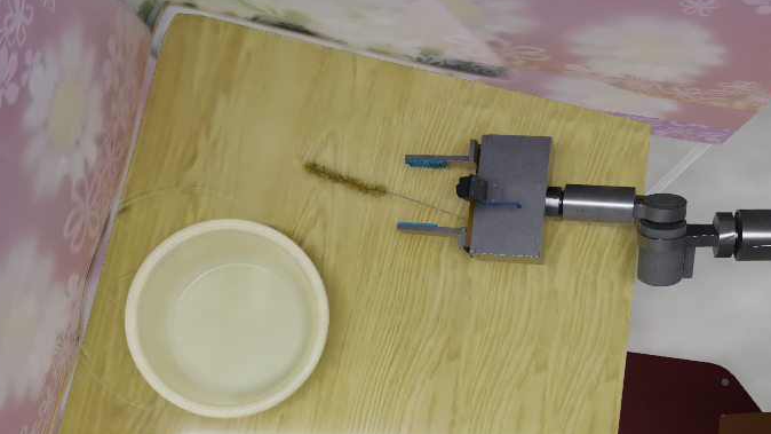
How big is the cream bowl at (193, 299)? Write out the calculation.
Actual size: about 22.8 cm
Edge pixels: (124, 318), (329, 318)
Apparent size = 329 - 124 = 205 px
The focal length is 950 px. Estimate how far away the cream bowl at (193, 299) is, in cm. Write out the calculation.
Depth = focal length * actual size / apparent size = 950 * 22.8 / 205 = 105.7 cm
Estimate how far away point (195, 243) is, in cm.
111.4
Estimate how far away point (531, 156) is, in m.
1.11
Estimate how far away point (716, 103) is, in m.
1.24
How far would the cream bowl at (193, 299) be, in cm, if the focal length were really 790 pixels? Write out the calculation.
Depth = focal length * actual size / apparent size = 790 * 22.8 / 205 = 87.9 cm
